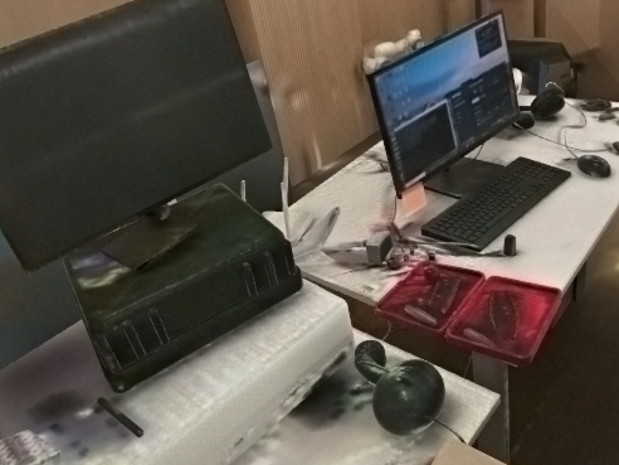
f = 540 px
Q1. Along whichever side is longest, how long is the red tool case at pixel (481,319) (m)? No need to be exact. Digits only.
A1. 0.3

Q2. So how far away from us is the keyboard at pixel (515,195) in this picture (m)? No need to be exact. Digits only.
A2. 1.4

